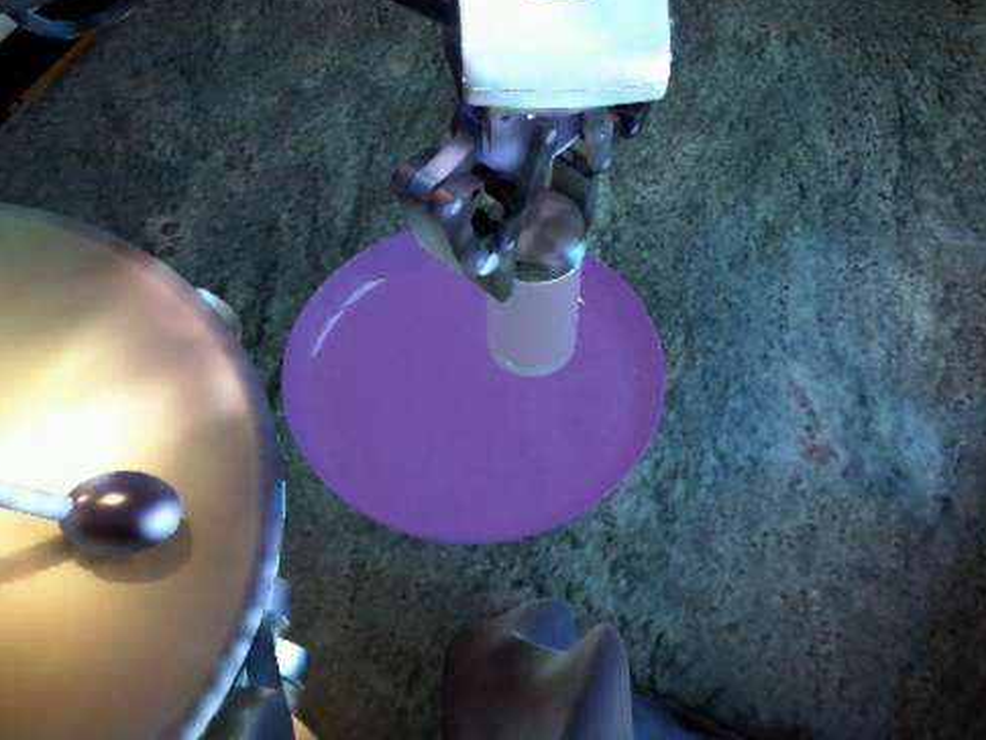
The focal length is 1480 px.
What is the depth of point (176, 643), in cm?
29.8
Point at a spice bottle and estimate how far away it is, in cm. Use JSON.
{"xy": [516, 333], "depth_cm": 66.9}
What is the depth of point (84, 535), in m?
0.30
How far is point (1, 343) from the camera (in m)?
0.34
